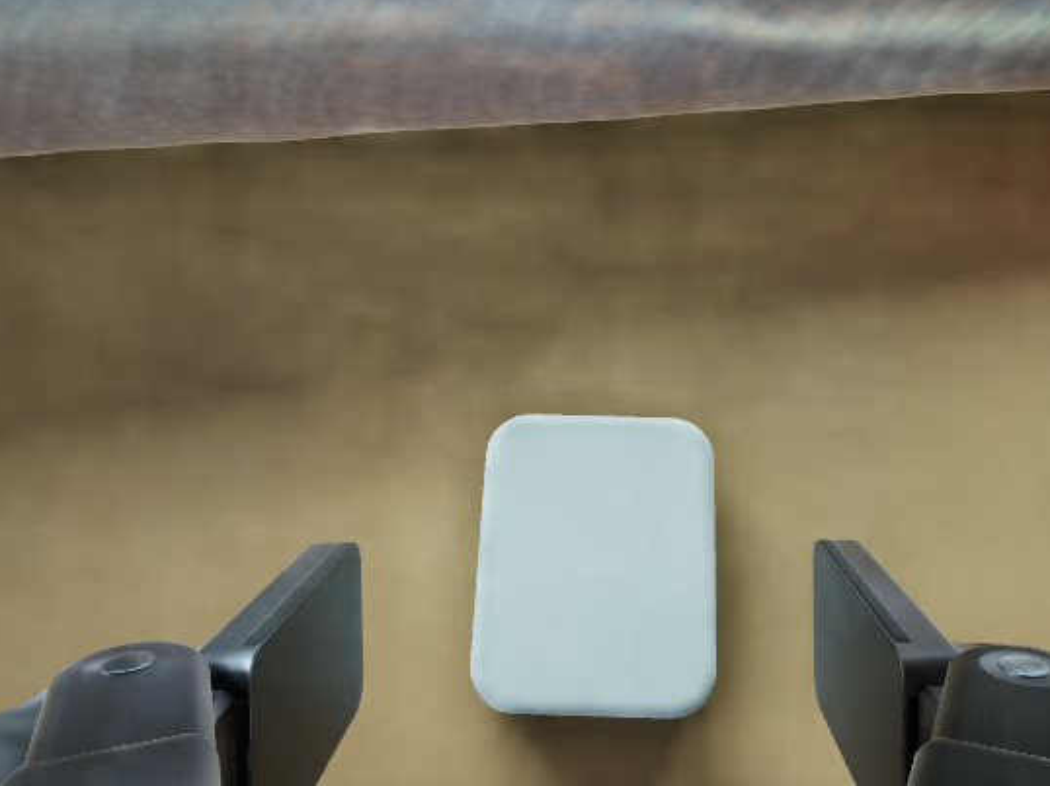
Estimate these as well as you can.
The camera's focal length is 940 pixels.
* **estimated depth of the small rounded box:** 172 mm
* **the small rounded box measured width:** 42 mm
